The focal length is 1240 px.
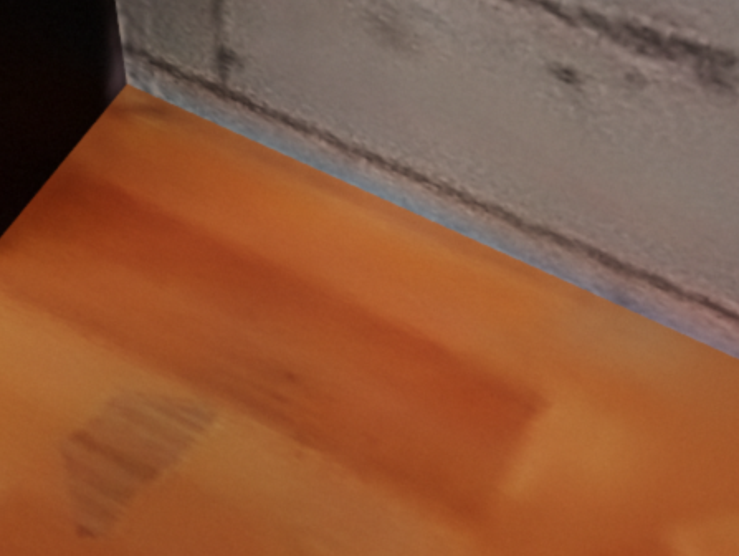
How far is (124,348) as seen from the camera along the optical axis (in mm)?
221

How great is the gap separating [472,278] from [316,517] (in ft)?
0.180

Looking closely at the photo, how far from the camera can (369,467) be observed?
0.213 m

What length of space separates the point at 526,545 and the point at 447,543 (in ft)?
0.043

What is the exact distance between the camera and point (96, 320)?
0.224 m

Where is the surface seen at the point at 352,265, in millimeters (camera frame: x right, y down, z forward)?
(-3, -2, 233)

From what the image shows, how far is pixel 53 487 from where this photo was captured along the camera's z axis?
207mm

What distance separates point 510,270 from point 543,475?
4.1cm

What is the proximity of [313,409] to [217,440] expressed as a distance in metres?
0.018

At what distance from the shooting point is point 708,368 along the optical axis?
0.227 metres

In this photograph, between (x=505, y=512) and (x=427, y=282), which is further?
(x=427, y=282)

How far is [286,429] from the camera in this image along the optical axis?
0.707 ft

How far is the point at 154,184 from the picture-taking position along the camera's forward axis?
240mm

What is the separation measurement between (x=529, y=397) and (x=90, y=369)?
78 mm

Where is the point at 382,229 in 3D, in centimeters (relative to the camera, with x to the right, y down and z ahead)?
(0.3, -0.9, 23.8)

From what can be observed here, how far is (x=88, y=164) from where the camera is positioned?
24.2 cm

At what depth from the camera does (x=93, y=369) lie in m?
0.219

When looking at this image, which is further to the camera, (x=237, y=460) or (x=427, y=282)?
(x=427, y=282)

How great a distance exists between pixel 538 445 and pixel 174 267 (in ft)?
0.242

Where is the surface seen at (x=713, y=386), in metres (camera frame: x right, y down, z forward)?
(0.061, 0.019, 0.225)
